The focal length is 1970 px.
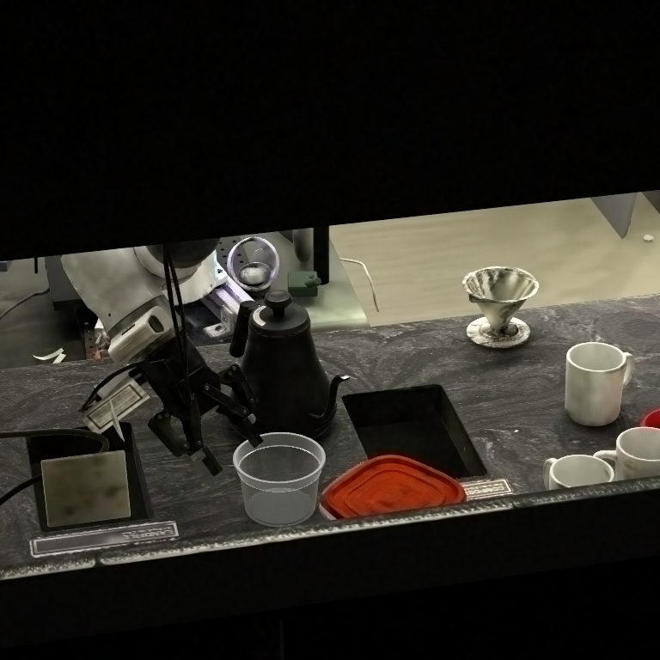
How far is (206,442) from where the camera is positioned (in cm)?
265.9

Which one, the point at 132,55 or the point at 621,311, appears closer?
the point at 132,55

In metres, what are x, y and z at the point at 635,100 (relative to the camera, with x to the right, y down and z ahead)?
(0.328, -0.247, 2.112)

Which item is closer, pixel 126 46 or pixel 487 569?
pixel 126 46

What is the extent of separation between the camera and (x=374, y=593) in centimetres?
236.4

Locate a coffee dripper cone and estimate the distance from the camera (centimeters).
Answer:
(510, 284), 290.4 centimeters

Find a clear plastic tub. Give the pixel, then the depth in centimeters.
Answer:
(290,478), 255.7 centimeters

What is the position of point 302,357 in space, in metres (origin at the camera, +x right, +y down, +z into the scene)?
(-0.036, 0.037, 2.615)

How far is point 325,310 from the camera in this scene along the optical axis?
3223 millimetres

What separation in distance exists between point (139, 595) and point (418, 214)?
0.564m

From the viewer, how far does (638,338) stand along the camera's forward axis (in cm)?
289.6

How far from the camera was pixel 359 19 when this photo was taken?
1995 mm

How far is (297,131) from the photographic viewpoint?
2041mm

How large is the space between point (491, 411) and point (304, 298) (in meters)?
0.619

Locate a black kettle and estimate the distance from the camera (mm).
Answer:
(269, 319), 2610 mm

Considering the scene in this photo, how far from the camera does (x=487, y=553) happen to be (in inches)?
93.41

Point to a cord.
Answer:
(14,435)

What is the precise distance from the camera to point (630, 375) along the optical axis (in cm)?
272.6

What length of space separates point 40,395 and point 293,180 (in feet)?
2.715

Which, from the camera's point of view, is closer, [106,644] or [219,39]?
[219,39]

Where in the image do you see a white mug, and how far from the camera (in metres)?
(585, 363), 2.718 metres

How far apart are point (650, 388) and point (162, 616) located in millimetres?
836
